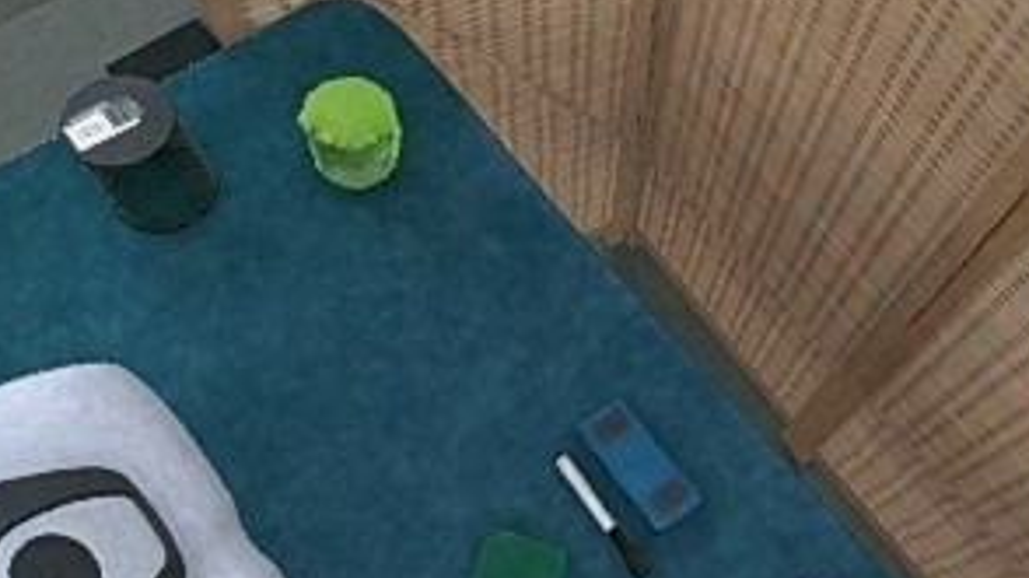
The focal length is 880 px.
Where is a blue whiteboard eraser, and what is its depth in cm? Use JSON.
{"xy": [617, 439], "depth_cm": 69.0}
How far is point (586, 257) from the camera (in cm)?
76.7
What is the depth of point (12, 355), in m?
0.699
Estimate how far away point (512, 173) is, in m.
0.789
